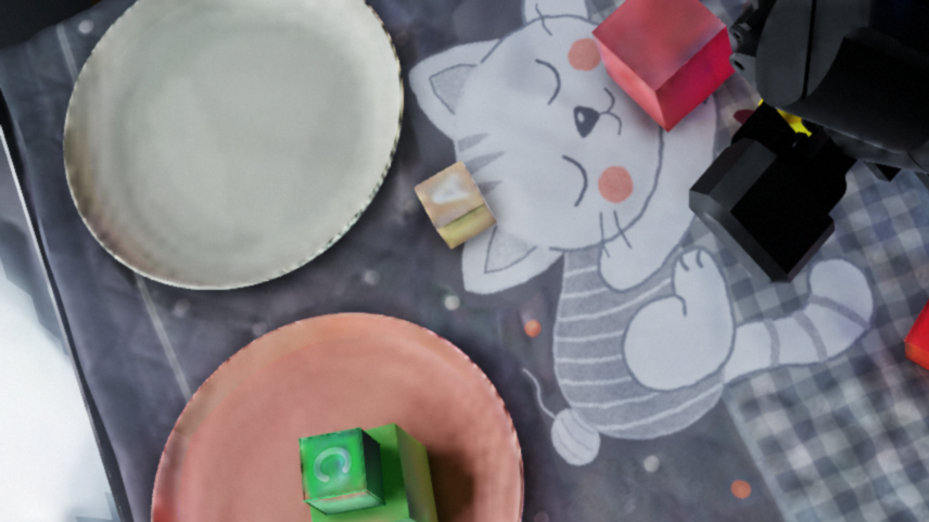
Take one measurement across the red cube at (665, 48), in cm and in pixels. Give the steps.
Actual size ~ 6.9 cm
Endpoints: (622, 3), (709, 95)
Size in pixels = sqrt((709 - 622)**2 + (95 - 3)**2) = 127 px
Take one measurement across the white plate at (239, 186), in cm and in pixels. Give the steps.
Actual size ~ 19.2 cm
Endpoints: (62, 144), (396, 144)
Size in pixels = 396 - 62 = 334 px
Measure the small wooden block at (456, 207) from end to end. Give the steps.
Actual size ~ 3.9 cm
Endpoints: (437, 173), (473, 236)
Size in pixels = sqrt((473 - 437)**2 + (236 - 173)**2) = 73 px
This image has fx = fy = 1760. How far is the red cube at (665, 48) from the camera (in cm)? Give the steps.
Distance = focal length * actual size / size in pixels = 1760 * 6.9 / 127 = 95.6 cm
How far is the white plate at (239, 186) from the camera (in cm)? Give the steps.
Distance = focal length * actual size / size in pixels = 1760 * 19.2 / 334 = 101.2 cm
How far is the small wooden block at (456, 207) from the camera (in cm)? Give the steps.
Distance = focal length * actual size / size in pixels = 1760 * 3.9 / 73 = 94.0 cm
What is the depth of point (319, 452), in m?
0.838
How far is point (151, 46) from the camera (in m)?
1.009
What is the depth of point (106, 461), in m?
0.960
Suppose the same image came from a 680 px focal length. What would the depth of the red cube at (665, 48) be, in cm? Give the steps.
Distance = focal length * actual size / size in pixels = 680 * 6.9 / 127 = 36.9 cm
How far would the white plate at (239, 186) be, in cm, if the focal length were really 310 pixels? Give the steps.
Distance = focal length * actual size / size in pixels = 310 * 19.2 / 334 = 17.8 cm
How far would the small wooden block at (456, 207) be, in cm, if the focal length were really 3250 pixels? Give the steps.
Distance = focal length * actual size / size in pixels = 3250 * 3.9 / 73 = 173.6 cm
